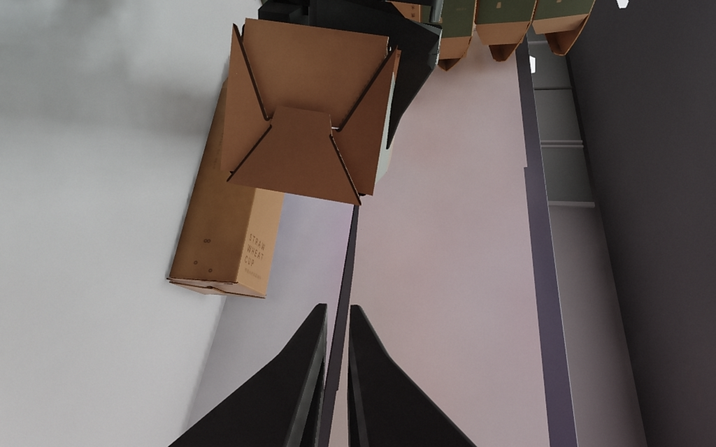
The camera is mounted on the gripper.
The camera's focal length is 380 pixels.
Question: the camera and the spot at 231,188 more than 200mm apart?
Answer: Yep.

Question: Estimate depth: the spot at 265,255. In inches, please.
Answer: About 14.6in from the camera.

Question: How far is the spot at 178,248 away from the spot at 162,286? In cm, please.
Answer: That's roughly 3.5cm.

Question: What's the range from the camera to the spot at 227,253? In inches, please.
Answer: About 12.9in from the camera.

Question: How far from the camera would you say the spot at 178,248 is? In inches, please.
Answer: 13.3in from the camera.

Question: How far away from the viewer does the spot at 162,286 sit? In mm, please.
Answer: Its depth is about 324mm.

